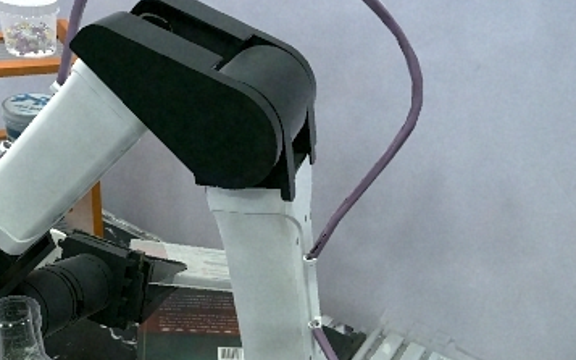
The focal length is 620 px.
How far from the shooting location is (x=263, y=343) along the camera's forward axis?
43.9cm

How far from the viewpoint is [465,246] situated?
68.5 centimetres

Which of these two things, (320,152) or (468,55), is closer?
(468,55)

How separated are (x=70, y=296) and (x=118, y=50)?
276 millimetres

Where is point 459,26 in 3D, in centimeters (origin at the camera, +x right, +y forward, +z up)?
(16.1, 58.8, 14.3)

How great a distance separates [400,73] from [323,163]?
0.148m

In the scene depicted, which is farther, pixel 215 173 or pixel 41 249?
pixel 41 249

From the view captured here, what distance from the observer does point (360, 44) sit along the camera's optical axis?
0.639 meters

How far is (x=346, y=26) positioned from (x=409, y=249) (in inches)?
10.38

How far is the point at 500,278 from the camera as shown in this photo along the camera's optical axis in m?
0.681

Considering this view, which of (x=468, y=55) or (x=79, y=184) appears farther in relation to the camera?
(x=468, y=55)

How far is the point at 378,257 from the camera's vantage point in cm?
74.9

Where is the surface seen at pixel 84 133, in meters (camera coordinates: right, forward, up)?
(-0.125, 0.395, 0.028)

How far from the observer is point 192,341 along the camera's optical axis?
0.705m

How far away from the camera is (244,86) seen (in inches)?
13.20

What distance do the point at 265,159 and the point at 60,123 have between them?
0.465ft

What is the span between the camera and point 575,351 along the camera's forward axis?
677 mm
